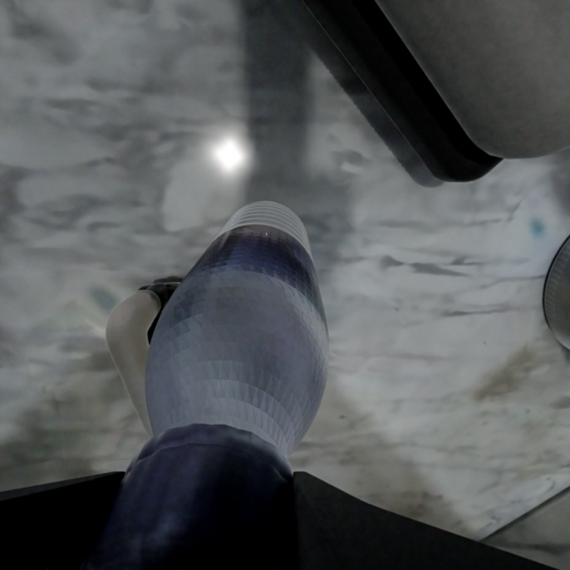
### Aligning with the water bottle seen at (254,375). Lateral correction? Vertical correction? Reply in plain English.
0.8 cm right and 2.4 cm up, then it's aligned.

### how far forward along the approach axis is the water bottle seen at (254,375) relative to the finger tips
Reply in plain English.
Still 0.8 cm.

